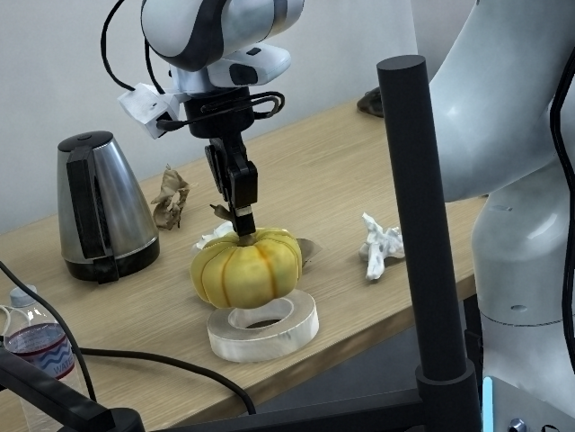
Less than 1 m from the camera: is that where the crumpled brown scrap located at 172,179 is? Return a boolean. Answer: false
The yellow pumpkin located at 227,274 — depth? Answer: 1.39 m
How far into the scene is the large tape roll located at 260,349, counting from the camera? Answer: 1.42 m
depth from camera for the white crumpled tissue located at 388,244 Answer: 1.59 m
